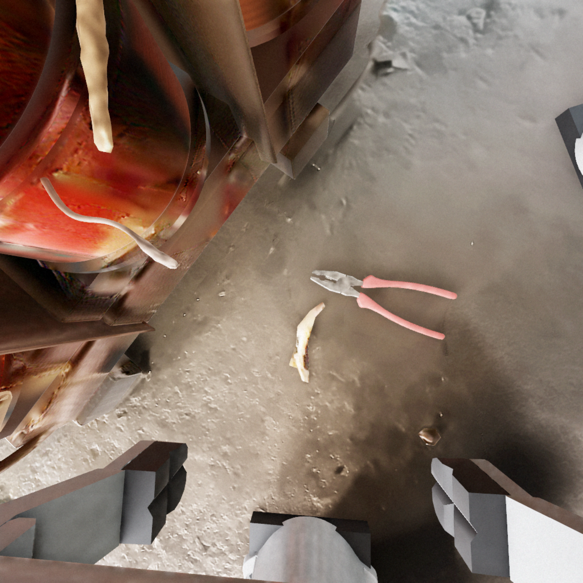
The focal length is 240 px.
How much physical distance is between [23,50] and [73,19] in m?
0.039

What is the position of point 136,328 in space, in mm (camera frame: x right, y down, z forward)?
(-195, 46, 299)

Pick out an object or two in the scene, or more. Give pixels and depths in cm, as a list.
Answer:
- red handled pliers (343, 288): 36.1 cm
- long thin curved scrap (300, 358): 36.4 cm

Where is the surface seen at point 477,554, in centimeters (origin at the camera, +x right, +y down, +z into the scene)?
(4.4, 6.2, 5.6)

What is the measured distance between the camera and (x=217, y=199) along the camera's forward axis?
28.7cm

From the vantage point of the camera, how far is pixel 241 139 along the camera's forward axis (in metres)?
0.274

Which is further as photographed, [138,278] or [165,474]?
[138,278]

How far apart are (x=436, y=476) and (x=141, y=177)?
0.752ft

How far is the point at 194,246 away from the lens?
0.312 metres

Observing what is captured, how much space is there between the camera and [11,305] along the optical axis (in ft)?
0.684

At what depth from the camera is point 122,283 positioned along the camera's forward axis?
0.869 feet

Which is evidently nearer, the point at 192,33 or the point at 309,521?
the point at 192,33

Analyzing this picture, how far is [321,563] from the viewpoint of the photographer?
293 mm

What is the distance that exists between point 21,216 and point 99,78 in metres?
0.091

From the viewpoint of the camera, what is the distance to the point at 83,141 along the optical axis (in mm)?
131

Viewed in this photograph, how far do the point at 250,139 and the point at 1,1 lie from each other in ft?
0.651

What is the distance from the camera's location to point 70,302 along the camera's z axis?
230 millimetres

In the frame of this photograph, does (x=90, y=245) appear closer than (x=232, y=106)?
Yes
